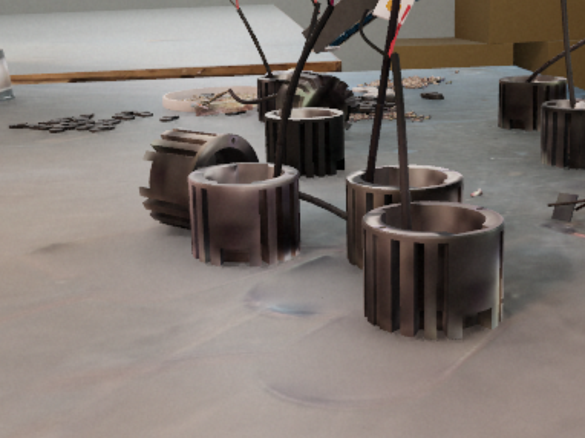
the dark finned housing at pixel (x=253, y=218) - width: 4.9 cm
